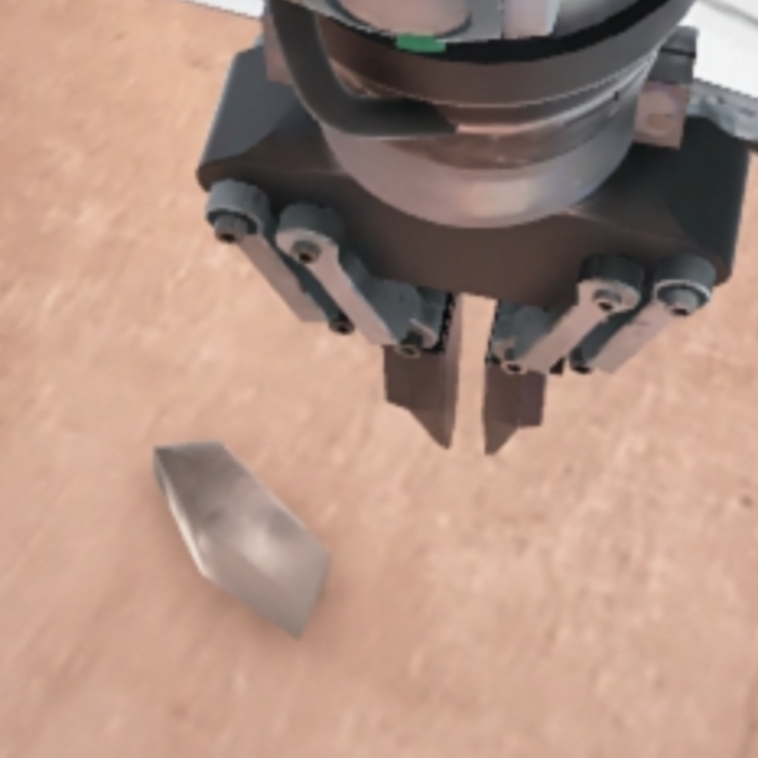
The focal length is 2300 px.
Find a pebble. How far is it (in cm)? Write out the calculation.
Pixel: (219, 525)
Edges: (199, 568), (273, 498)
Apparent size = √((273 - 199)² + (568 - 498)²) = 102 px
Physical size ≈ 2.3 cm
Depth = focal length × physical size / apparent size = 2300 × 2.3 / 102 = 51.9 cm
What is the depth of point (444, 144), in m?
0.338
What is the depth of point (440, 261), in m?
0.403
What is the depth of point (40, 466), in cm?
54.8
